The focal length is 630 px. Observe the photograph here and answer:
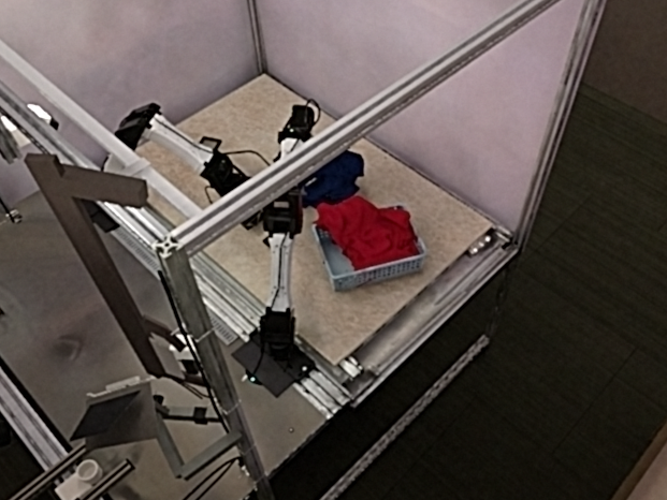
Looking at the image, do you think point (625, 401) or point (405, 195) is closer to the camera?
point (405, 195)

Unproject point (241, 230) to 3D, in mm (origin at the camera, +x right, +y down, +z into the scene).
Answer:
(-283, -60, 1964)

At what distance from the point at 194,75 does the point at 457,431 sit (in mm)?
1620

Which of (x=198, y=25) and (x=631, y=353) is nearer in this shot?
(x=198, y=25)

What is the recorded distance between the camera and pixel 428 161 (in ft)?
6.853

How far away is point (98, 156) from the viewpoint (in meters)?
2.195

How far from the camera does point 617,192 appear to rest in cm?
303.7

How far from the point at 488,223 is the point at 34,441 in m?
1.393

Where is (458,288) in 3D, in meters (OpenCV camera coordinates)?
(0.378, 0.116, 1.871)

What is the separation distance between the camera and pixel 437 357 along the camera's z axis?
2.505m

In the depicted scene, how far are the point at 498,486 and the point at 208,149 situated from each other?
151.3 cm

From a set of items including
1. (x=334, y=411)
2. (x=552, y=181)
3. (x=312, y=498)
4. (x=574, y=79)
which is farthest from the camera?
(x=552, y=181)

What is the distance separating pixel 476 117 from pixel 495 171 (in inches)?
6.93

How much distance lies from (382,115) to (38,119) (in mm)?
504

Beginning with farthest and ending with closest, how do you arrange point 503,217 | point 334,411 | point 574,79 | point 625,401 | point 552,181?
point 552,181 > point 625,401 > point 503,217 > point 334,411 > point 574,79

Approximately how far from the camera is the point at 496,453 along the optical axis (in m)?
2.247

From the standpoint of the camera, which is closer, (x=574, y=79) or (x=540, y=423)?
(x=574, y=79)

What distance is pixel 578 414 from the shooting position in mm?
2327

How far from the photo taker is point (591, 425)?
2298 millimetres

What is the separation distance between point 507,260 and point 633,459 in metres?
0.960

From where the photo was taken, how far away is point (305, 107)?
172.4cm

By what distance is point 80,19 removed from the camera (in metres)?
1.893

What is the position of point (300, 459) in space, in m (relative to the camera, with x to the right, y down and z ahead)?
(-0.120, 0.769, 2.266)
